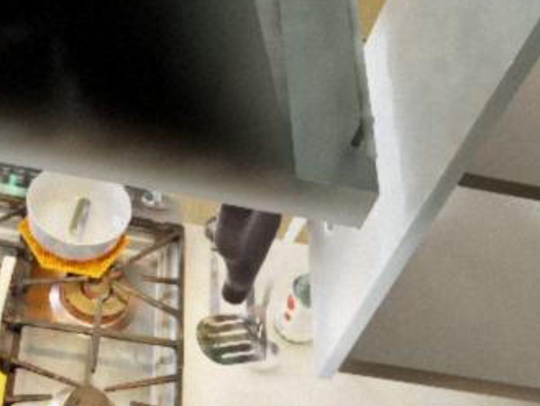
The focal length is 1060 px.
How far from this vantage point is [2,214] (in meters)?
1.85

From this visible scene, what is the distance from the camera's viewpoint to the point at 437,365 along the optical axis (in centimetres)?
118.2

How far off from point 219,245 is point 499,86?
439 millimetres

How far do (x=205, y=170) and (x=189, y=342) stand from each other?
89.7 centimetres

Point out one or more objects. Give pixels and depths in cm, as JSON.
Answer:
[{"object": "slotted turner", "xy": [209, 349], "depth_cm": 128.7}]

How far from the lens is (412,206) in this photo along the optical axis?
3.274ft

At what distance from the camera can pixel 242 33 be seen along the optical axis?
821 millimetres

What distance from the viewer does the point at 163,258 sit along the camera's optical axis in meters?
1.92

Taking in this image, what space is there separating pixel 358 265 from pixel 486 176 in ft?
0.69

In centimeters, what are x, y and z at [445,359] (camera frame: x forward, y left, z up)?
(119.2, -19.5, -17.4)

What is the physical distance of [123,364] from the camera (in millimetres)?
1752

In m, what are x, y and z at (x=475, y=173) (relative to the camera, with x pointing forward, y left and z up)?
(0.946, -0.178, 0.025)

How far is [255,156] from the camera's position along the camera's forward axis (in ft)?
3.02

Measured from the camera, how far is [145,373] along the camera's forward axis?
1752mm

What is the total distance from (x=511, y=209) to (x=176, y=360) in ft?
2.01
